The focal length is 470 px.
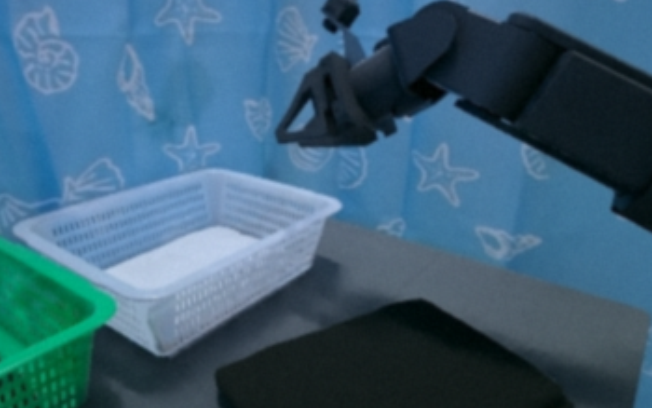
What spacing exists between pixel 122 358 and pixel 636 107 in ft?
1.65

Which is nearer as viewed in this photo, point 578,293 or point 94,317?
point 94,317

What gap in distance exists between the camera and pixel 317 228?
632mm

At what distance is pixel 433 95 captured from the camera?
1.565 ft

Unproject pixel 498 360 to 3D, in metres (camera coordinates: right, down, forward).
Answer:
(0.165, 0.156, 0.463)

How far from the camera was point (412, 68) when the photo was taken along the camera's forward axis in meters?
0.42

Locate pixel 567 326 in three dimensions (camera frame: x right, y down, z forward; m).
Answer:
(0.285, 0.152, 0.584)

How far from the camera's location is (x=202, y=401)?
0.41 meters

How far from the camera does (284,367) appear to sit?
42.7 centimetres

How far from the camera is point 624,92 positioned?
1.236ft

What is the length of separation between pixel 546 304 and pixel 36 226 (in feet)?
2.11

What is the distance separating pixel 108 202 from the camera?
607 mm

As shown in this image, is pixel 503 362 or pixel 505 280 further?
pixel 505 280

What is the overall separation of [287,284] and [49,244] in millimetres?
300

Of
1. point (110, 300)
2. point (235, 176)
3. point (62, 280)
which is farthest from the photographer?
point (235, 176)

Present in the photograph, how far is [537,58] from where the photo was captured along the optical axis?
38.6 cm

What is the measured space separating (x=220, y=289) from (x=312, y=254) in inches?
7.30
